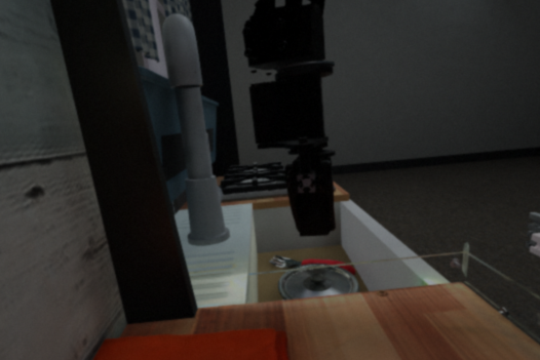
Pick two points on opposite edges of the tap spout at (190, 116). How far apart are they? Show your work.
True size: about 15.3 cm
Edges: (176, 14), (199, 179)
Size in pixels = sqrt((199 - 176)^2 + (179 - 14)^2) = 167 px
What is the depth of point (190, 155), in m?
0.359
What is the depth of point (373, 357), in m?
0.182
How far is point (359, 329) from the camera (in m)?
0.206
